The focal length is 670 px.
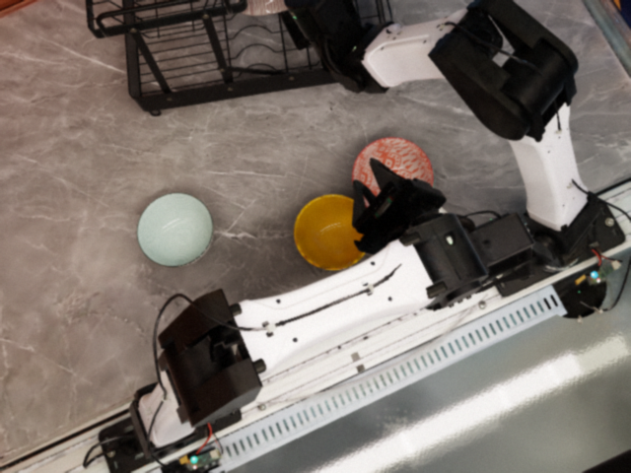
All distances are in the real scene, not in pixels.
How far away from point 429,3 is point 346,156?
29.8cm

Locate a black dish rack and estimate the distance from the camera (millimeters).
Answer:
[132, 41], 1083 millimeters

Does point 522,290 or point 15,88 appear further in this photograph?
point 15,88

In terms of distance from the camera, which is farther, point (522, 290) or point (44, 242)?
point (44, 242)

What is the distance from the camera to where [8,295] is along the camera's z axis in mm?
1040

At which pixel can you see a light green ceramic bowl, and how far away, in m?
(174, 226), 1.026 m

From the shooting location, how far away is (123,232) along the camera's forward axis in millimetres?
1047

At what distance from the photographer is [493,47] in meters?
0.626

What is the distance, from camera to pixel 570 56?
653 millimetres

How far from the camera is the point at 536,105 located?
649 mm

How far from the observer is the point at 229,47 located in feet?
3.646

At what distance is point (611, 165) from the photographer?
1.012 m

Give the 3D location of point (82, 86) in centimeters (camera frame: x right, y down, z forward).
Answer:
(-38.8, -25.0, 111.5)

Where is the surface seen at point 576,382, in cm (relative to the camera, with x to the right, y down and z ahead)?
(36.6, 20.6, 94.0)

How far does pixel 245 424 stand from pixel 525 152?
540mm

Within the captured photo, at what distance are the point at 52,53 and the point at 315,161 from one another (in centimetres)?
49.2

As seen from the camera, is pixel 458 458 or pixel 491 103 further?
pixel 458 458

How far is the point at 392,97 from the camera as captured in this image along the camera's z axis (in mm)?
1067

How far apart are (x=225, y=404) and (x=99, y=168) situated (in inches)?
25.07
